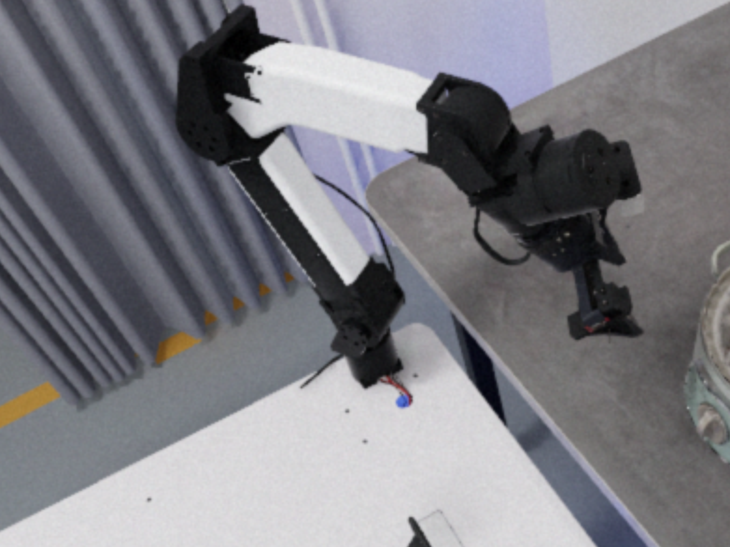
What depth does the camera see the surface at (271,202) at in inches?
32.3 in

What's the distance from my viewpoint to the surface at (221,273) in inches?
85.9 in

Give an estimate of the distance between the surface at (271,202) and the surface at (482,493). (in inches)
14.4 in

What depth would a depth sensor at the camera report for the surface at (172,465) in inches?
37.8 in

